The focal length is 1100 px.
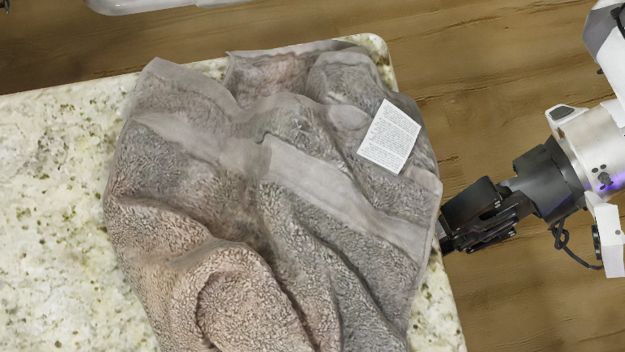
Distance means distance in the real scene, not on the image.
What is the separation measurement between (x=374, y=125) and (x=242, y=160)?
0.13 metres

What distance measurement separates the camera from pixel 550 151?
105.8 cm

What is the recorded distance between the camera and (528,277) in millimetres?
1882

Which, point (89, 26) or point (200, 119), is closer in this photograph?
point (200, 119)

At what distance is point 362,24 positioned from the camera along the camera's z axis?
2.06 m

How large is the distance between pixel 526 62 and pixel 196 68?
1.09 meters

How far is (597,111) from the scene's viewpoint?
3.460 feet

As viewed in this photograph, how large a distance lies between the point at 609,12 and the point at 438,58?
110.3 cm

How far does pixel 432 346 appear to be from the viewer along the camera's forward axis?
979 mm

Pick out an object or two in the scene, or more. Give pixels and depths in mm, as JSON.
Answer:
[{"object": "towel", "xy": [338, 239], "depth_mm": 964}]

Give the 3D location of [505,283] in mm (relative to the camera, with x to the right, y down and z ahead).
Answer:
(329, 182, 1877)

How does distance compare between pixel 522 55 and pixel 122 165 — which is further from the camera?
pixel 522 55

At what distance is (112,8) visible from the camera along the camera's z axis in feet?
6.68

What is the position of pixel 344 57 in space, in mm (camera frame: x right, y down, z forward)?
(30, -111, 1031)

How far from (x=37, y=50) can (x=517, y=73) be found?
885mm

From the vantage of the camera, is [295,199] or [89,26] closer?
[295,199]

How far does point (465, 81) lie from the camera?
2019mm

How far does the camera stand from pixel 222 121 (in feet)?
3.44
